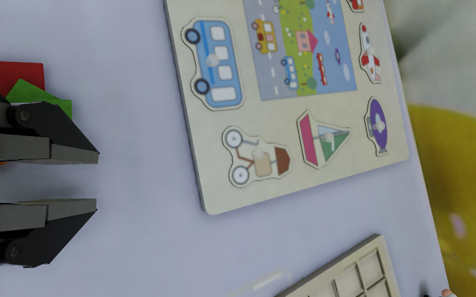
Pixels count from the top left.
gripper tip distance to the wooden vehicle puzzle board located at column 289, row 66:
185 mm
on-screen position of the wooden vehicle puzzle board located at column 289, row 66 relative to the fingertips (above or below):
above
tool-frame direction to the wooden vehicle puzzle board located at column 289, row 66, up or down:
up
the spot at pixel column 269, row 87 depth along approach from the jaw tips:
89 mm
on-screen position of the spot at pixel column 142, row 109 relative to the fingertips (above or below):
above
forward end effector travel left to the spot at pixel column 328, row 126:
118 mm
